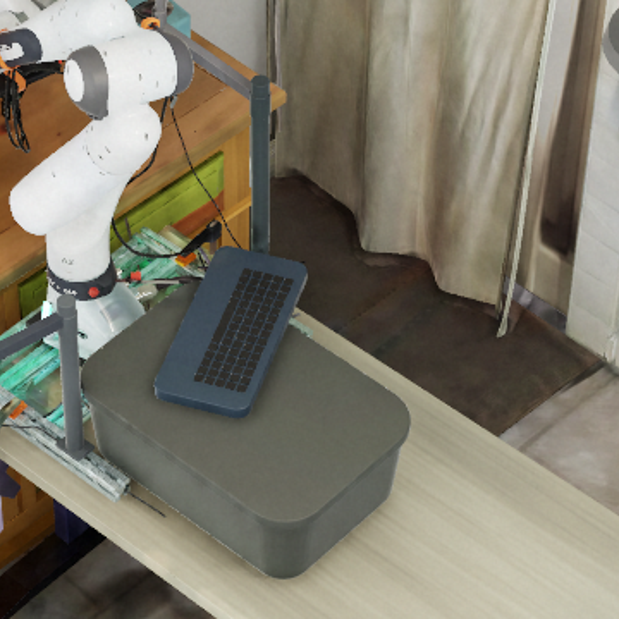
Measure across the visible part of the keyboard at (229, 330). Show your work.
True size: about 17.5 cm
Opposite edges: (187, 312), (276, 350)
Apparent size = sqrt((276 - 187)^2 + (350 - 312)^2) = 97 px
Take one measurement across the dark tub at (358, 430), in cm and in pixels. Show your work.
True size: about 38.0 cm
Opposite edges: (177, 511), (305, 333)
Apparent size = sqrt((305 - 177)^2 + (511 - 333)^2) = 219 px
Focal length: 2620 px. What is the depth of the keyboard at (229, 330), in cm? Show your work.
Depth = focal length * true size / apparent size = 2620 * 17.5 / 97 = 472.7 cm
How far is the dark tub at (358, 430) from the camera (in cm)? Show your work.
Depth = focal length * true size / apparent size = 2620 * 38.0 / 219 = 454.6 cm
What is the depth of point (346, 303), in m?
5.89
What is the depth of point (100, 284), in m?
4.64
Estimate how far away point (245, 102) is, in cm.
506.7
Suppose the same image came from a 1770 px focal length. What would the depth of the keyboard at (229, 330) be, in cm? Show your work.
Depth = focal length * true size / apparent size = 1770 * 17.5 / 97 = 319.3 cm
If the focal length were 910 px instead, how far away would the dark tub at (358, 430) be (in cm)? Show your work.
Depth = focal length * true size / apparent size = 910 * 38.0 / 219 = 157.9 cm
